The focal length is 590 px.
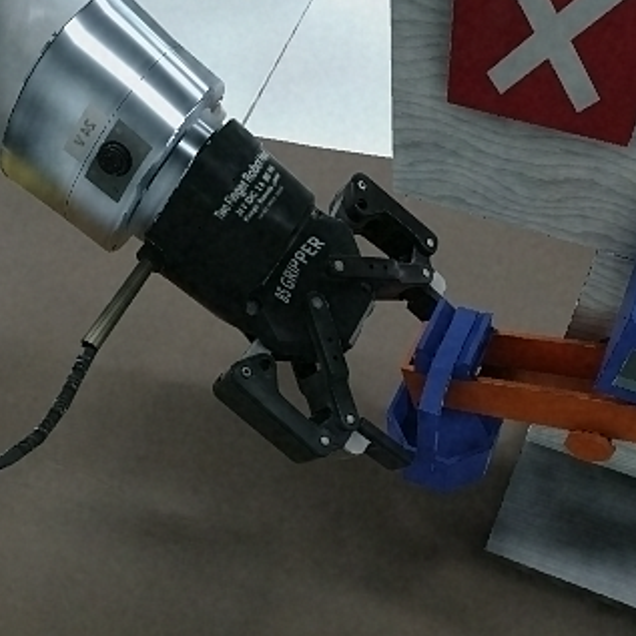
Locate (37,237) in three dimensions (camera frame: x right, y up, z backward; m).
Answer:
(-0.230, 0.050, -0.578)

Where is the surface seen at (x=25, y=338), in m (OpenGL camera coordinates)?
(-0.218, -0.029, -0.500)

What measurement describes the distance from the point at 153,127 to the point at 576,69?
15.2 centimetres

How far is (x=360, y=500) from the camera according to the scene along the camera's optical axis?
0.38 m

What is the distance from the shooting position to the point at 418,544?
0.35m

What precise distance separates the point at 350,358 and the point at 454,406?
174 mm

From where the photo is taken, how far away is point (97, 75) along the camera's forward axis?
0.846 ft

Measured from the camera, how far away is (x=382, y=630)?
1.039 ft

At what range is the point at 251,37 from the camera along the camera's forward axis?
76.4 cm

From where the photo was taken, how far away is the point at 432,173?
27.6 cm

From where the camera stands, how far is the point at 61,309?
51.6 cm

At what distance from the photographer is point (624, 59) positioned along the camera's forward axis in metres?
0.19

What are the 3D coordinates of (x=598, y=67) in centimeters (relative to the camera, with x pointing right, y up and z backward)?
(8.8, 7.1, -19.8)

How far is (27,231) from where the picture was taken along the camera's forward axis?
58.5 cm
